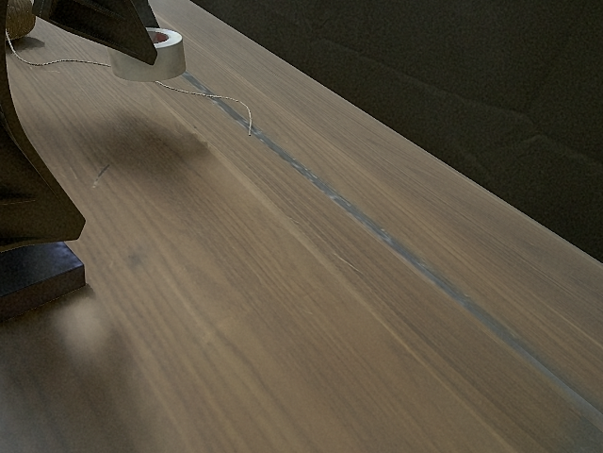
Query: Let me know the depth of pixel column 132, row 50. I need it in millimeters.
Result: approximately 317 mm
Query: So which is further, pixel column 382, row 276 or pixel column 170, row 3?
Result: pixel column 170, row 3
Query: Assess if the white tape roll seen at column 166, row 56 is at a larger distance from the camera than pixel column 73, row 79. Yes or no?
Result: no
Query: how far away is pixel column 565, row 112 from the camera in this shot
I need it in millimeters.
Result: approximately 480 mm
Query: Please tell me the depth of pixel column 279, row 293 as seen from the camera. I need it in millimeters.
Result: approximately 279 mm
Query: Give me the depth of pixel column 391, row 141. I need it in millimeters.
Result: approximately 592 mm
